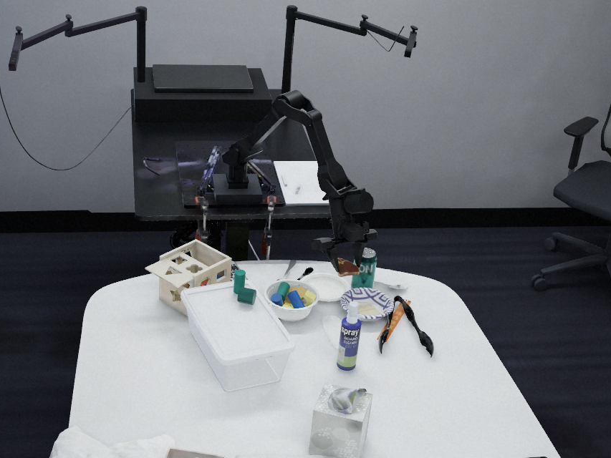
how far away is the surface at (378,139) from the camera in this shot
I'd estimate 4.6 m.
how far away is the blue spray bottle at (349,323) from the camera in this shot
I'd estimate 2.5 m.
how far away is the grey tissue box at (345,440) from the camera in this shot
I'd estimate 2.3 m.
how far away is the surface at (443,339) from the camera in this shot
I'd estimate 2.7 m.
